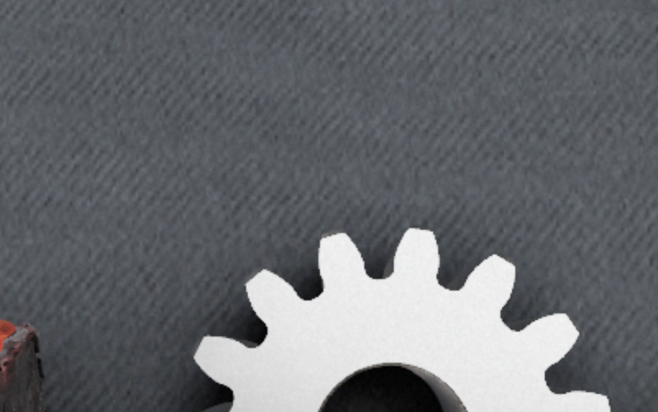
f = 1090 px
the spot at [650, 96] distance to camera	5.3 inches
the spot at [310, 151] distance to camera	5.3 inches
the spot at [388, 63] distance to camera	5.4 inches
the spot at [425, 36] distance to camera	5.4 inches
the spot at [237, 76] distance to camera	5.3 inches
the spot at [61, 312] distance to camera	5.2 inches
